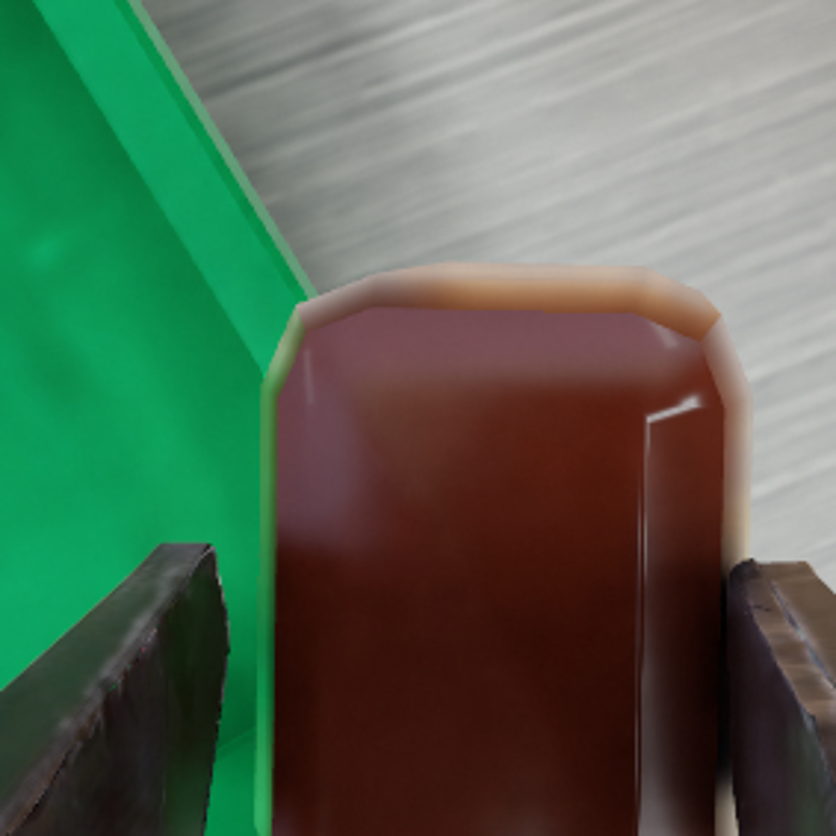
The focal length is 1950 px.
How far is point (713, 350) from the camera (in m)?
0.146
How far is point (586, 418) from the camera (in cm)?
14.3
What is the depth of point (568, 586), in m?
0.143
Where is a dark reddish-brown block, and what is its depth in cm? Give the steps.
Location: (565, 701)
Edge pixels: (257, 599), (726, 606)
Size in pixels = sqrt((726 - 257)^2 + (606 - 599)^2) = 469 px
Real size ≈ 3.5 cm
Depth = focal length * real size / size in pixels = 1950 * 3.5 / 469 = 14.6 cm
